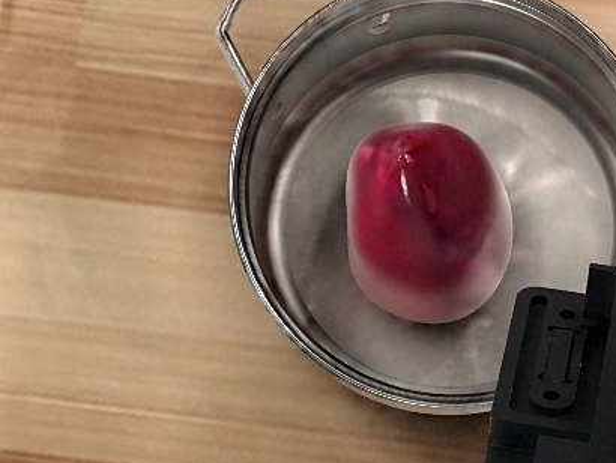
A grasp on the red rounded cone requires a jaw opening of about 3.8 centimetres.
